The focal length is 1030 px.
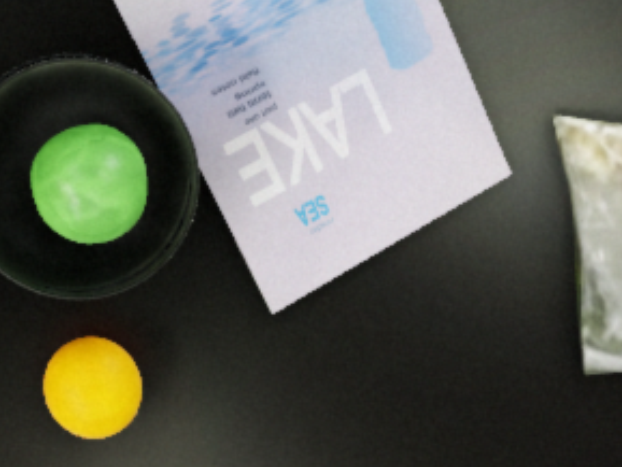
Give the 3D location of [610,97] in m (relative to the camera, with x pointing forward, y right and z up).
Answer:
(0.866, 0.236, 0.107)

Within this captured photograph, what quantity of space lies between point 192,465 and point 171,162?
10.04 inches

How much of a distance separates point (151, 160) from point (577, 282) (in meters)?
0.366

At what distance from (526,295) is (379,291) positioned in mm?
124

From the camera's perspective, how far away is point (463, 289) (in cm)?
85.8

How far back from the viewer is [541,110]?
855mm

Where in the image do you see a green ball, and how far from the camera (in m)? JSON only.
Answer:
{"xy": [76, 181], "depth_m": 0.665}

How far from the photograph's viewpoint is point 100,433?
75.5 cm

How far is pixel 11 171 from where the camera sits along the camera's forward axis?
735 mm

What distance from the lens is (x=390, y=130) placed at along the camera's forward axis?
32.51 inches

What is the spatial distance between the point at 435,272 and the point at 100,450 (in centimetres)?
30.8

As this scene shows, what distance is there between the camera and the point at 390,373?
85.3 cm

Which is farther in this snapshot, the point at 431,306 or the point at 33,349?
the point at 431,306

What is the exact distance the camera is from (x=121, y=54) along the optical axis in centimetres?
77.7

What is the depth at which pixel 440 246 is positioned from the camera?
2.788 ft

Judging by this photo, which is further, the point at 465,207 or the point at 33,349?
the point at 465,207

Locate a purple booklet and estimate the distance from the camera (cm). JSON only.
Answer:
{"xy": [345, 13], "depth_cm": 80.9}

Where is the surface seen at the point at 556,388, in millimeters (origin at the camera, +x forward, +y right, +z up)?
(886, 204, -131)
